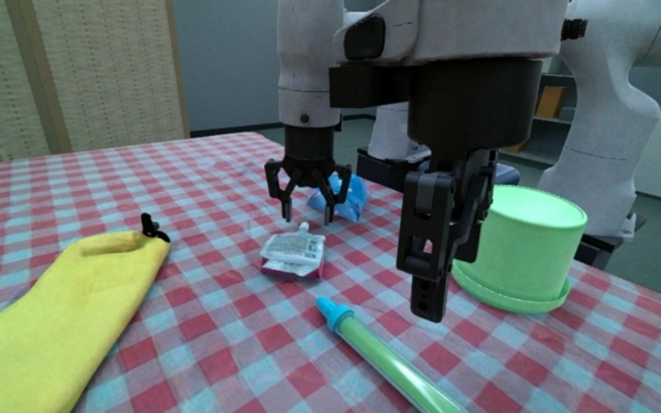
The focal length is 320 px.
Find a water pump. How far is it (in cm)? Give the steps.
Location: (404, 369)
Edges: (379, 372), (397, 351)
Apparent size = sqrt((397 - 379)**2 + (372 - 351)**2) = 28 px
True size ~ 2.5 cm
Depth = focal length * true size / apparent size = 320 * 2.5 / 28 = 28.6 cm
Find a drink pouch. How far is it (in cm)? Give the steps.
Location: (281, 253)
Edges: (263, 247), (323, 254)
Apparent size = sqrt((323 - 263)**2 + (254 - 247)**2) = 60 px
True size ~ 8.4 cm
Depth = focal length * true size / apparent size = 320 * 8.4 / 60 = 44.8 cm
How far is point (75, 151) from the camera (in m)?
1.062
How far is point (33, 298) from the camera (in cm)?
35.3
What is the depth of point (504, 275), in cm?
39.0
